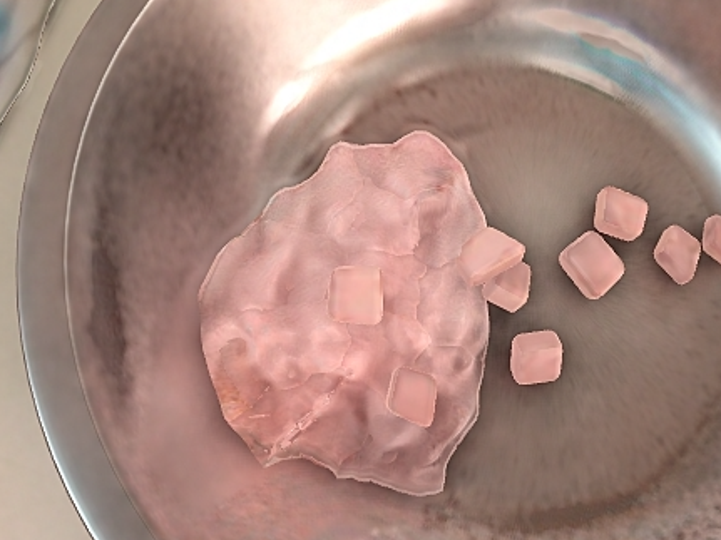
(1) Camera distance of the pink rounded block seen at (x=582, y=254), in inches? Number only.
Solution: 7.9
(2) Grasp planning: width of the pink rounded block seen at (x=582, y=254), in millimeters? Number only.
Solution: 20
